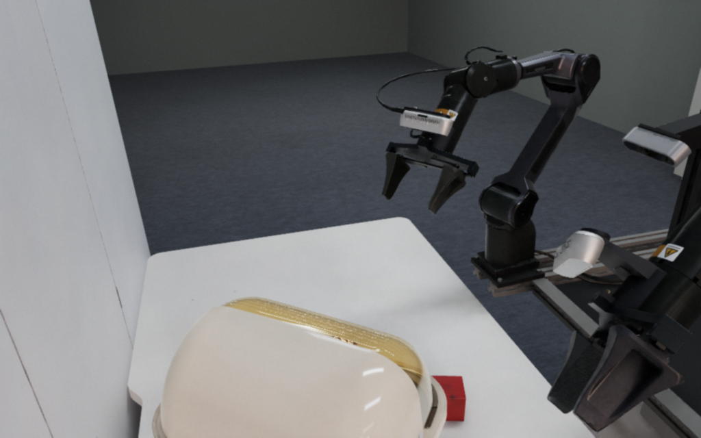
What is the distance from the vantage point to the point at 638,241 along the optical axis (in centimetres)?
119.7

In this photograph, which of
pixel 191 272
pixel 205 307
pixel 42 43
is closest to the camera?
pixel 42 43

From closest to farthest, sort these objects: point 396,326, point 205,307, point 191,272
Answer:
point 396,326 < point 205,307 < point 191,272

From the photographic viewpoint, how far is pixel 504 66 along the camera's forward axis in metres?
0.888

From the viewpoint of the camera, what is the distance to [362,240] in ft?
4.473

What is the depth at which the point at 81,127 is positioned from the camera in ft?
2.878

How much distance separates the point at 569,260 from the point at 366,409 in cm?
25.4

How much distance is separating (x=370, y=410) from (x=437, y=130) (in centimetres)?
42.0

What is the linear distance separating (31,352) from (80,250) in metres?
0.248

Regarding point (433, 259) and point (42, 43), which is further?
point (433, 259)

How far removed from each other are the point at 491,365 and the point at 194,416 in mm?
542

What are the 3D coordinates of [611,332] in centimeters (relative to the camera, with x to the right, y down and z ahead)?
(19.9, 8.6, 39.8)

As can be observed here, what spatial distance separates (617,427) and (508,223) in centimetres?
53.0

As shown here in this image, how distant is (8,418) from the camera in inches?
18.82

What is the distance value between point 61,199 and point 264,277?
1.830ft

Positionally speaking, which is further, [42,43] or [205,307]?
[205,307]

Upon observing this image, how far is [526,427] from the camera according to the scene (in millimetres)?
805

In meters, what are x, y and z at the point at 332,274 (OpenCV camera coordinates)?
(-0.042, 0.129, 1.221)

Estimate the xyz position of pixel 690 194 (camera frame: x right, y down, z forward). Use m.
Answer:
(0.475, -0.035, 0.729)

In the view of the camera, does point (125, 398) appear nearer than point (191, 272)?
Yes

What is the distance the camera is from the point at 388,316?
1.068m

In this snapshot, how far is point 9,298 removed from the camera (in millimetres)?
517

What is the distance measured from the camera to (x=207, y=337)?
2.077 ft
